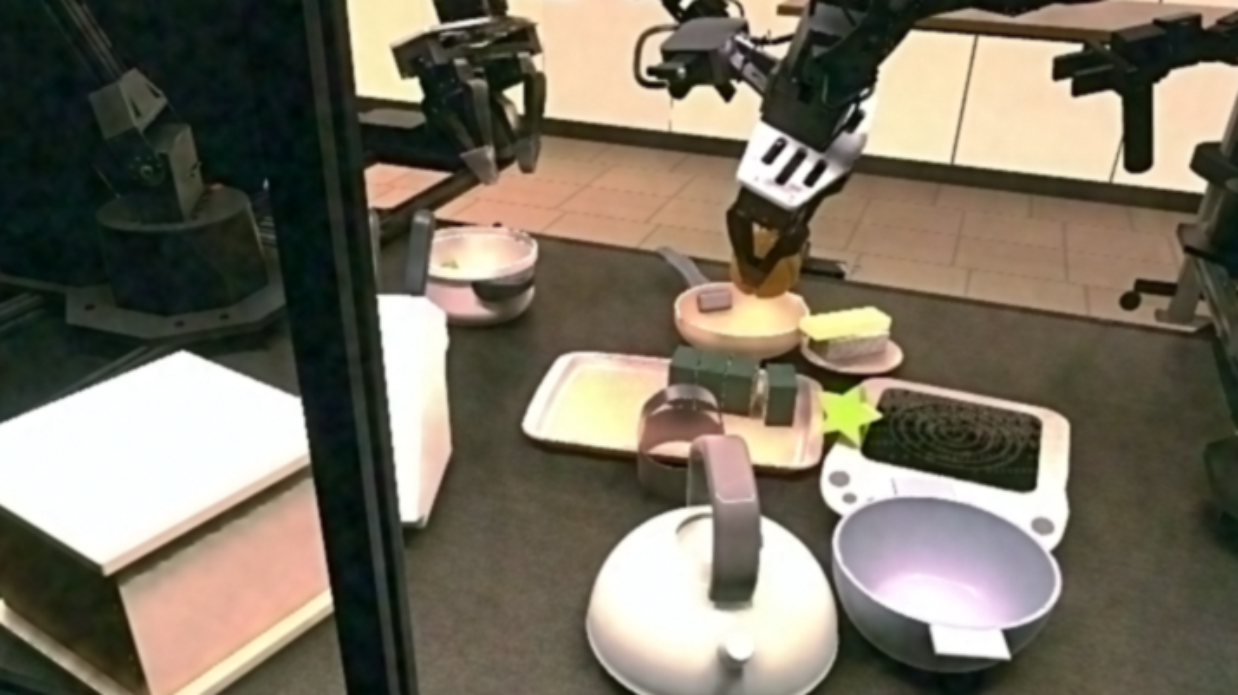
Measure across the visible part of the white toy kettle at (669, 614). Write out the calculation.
Physical size ≈ 12.2 cm
Edges: (598, 657), (796, 539)
Size in pixels = √((796 - 598)² + (657 - 539)²) = 230 px
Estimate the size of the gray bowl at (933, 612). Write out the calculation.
Physical size ≈ 12.1 cm
Edges: (841, 519), (1031, 637)
Size in pixels = √((1031 - 841)² + (637 - 519)²) = 224 px
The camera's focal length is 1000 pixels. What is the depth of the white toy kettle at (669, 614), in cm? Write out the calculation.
Distance = focal length × physical size / size in pixels = 1000 × 12.2 / 230 = 53.0 cm
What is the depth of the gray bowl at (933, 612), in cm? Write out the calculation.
Distance = focal length × physical size / size in pixels = 1000 × 12.1 / 224 = 54.0 cm
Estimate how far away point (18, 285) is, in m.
0.898
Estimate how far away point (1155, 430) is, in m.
0.780
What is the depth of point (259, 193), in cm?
116.3
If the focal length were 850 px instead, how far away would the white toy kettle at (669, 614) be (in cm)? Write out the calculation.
Distance = focal length × physical size / size in pixels = 850 × 12.2 / 230 = 45.1 cm
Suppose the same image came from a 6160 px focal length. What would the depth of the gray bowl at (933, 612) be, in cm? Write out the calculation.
Distance = focal length × physical size / size in pixels = 6160 × 12.1 / 224 = 332.8 cm
